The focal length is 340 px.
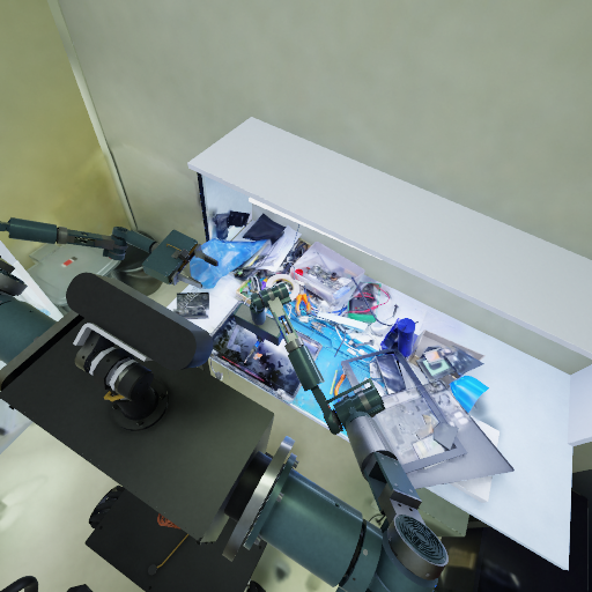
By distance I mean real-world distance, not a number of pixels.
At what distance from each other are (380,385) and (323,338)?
24.6cm

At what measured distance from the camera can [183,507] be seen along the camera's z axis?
389mm

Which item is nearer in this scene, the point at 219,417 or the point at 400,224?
the point at 219,417

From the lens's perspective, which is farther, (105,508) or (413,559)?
(105,508)

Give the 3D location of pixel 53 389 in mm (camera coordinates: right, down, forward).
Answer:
(-313, 120, 445)

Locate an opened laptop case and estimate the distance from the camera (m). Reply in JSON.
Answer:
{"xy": [414, 415], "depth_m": 1.030}

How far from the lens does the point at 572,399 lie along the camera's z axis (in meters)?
1.17

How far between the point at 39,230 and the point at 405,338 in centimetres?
106.1

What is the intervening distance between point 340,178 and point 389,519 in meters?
0.84

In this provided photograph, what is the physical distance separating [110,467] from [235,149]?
2.913ft

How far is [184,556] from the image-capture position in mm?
1184

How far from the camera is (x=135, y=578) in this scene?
1.14 meters

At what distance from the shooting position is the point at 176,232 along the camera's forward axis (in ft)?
3.37

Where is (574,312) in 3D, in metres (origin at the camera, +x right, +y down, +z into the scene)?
(0.659, 0.040, 0.817)

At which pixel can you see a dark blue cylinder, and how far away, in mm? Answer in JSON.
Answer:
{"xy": [399, 328], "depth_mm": 1059}

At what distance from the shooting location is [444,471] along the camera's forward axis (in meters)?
0.94

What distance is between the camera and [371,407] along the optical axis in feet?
2.48

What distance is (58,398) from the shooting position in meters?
0.44

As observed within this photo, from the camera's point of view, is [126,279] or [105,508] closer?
[105,508]
